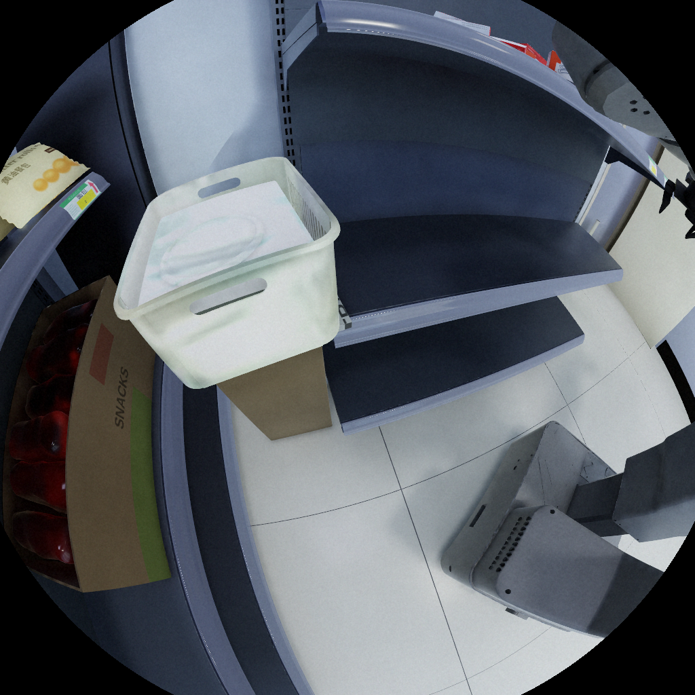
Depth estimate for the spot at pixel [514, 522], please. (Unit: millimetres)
404 millimeters
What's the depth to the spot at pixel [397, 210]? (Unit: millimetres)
640 millimeters
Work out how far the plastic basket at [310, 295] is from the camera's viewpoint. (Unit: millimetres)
305 millimeters
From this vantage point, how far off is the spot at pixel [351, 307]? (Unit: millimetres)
454 millimeters
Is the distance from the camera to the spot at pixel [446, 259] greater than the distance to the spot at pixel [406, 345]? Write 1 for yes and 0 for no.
0
